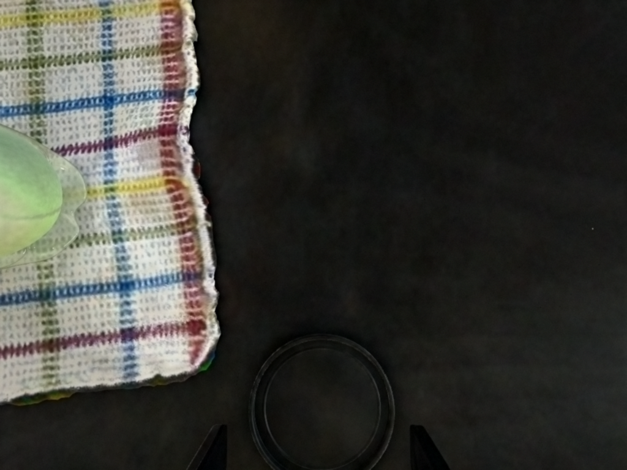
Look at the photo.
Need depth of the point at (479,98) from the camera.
Depth: 16.8 centimetres.

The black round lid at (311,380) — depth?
Roughly 15.3 centimetres.

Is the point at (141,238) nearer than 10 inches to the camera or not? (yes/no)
yes

